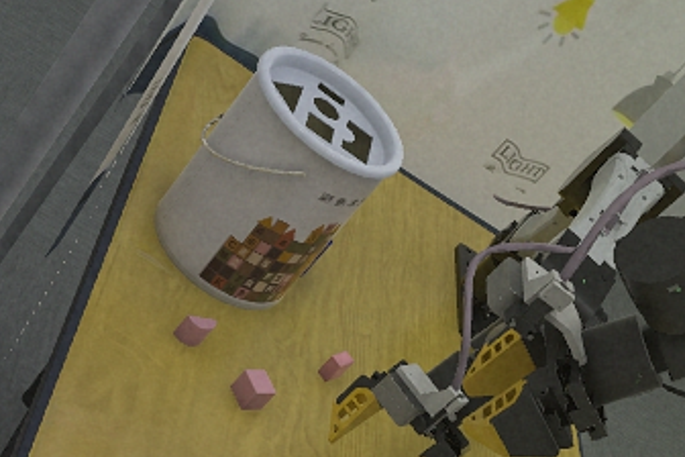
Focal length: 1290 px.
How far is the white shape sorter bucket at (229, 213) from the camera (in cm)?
134.7
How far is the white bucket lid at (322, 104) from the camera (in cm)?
129.7
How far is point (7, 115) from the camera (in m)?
2.636
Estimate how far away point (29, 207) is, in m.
2.027
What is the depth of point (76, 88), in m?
0.662
